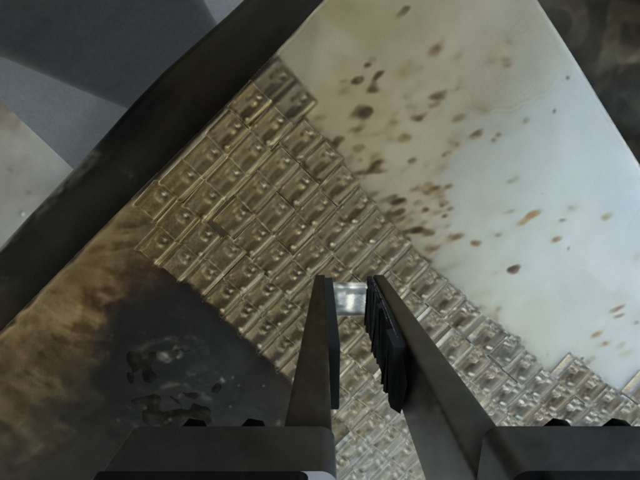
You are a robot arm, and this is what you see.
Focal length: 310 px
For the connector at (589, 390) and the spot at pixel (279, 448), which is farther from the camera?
The connector at (589, 390)

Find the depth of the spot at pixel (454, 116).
Approximately 0.146 m

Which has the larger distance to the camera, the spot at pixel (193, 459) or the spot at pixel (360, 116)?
The spot at pixel (360, 116)

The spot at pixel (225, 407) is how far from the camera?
Approximately 0.168 m

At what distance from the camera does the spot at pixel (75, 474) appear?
Approximately 0.172 m

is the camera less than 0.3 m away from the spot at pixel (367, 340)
Yes

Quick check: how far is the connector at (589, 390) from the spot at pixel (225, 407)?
Approximately 0.201 m

